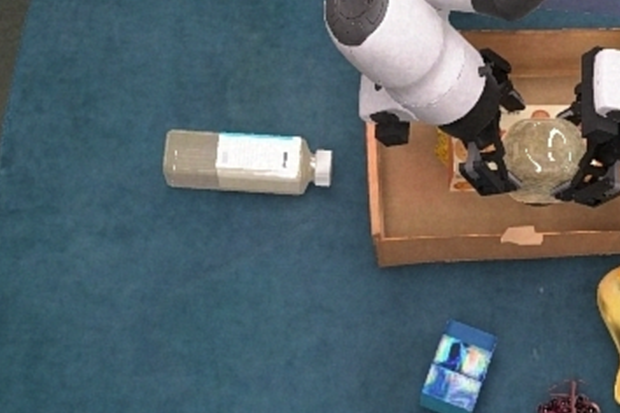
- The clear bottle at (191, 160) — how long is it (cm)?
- 18 centimetres
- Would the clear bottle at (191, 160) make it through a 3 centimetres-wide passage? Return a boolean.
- false
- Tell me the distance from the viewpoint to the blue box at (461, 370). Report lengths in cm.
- 165 centimetres
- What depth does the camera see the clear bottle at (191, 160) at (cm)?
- 172 centimetres
